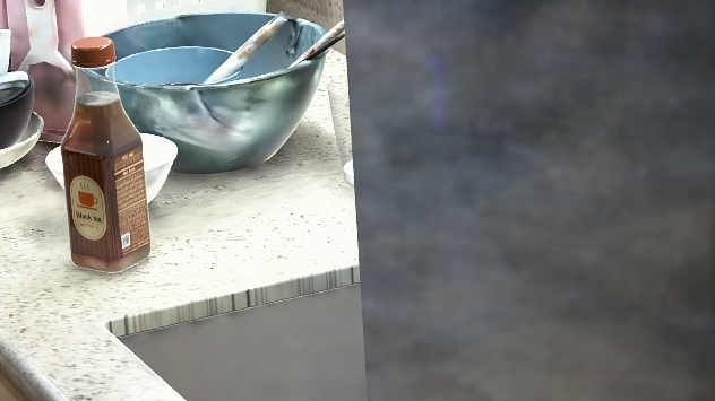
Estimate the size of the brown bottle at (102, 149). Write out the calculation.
True size ~ 19.5 cm
Edges: (94, 67), (114, 273)
Size in pixels = sqrt((114 - 94)**2 + (273 - 67)**2) = 207 px
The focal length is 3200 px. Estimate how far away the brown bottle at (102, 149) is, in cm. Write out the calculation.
Depth = focal length * true size / size in pixels = 3200 * 19.5 / 207 = 301.4 cm
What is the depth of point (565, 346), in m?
1.563
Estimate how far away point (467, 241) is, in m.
1.642
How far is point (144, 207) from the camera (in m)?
2.995
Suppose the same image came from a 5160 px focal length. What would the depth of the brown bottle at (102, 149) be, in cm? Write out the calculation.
Depth = focal length * true size / size in pixels = 5160 * 19.5 / 207 = 486.1 cm
